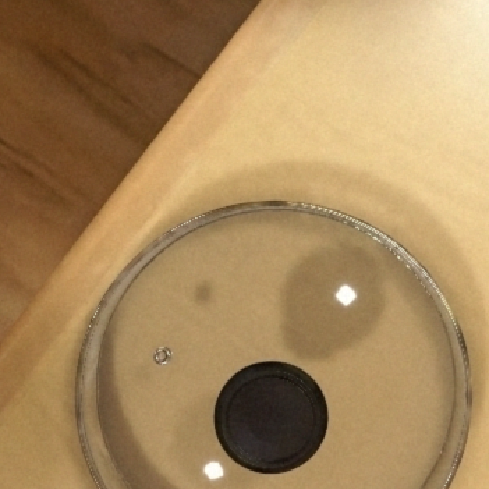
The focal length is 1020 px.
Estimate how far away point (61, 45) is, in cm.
129.9
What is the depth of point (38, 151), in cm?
130.6
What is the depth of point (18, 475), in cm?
56.0
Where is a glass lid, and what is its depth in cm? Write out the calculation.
Location: (266, 403)
Edges: (75, 396), (471, 396)
Apparent size = 471 - 75 = 396 px
Physical size ≈ 20.5 cm
Distance from the camera = focal length · physical size / apparent size = 1020 · 20.5 / 396 = 52.8 cm
